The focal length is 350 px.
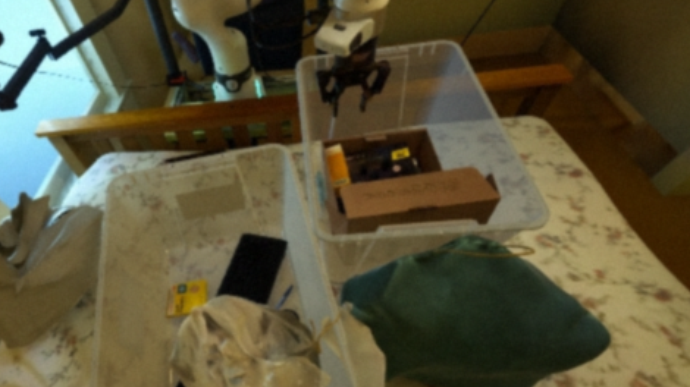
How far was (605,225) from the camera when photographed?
0.99 m

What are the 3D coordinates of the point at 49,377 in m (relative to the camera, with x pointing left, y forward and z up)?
(0.610, 0.549, -0.380)

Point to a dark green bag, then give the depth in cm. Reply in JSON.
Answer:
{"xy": [492, 320], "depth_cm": 49.9}

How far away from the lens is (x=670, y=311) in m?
0.84

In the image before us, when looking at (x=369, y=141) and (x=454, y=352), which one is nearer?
(x=454, y=352)

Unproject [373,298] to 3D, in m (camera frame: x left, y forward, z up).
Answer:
(-0.029, 0.480, -0.146)

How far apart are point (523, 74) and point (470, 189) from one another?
598 mm

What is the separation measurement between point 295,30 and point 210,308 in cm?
108.0

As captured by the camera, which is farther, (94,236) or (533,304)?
(94,236)

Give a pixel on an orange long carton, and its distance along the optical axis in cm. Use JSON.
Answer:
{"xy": [333, 160], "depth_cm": 93.5}

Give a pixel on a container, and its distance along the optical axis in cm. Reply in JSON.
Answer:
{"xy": [135, 384], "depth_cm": 51.4}

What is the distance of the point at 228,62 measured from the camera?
1.02m

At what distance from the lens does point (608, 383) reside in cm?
71.9

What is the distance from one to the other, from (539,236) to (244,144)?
2.767ft

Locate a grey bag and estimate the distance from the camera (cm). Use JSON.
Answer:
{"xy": [59, 268], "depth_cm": 55.8}

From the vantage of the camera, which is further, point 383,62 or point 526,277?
point 383,62

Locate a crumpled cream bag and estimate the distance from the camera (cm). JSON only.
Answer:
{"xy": [240, 339], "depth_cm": 58.0}

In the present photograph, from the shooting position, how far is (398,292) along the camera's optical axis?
0.47 metres

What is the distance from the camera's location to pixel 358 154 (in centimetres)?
100.7

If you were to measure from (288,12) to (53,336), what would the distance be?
1.25 m

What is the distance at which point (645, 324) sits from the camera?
80.9 cm

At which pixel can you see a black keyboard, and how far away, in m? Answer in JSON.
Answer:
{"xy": [253, 260], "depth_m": 0.823}

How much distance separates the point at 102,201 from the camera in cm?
86.1
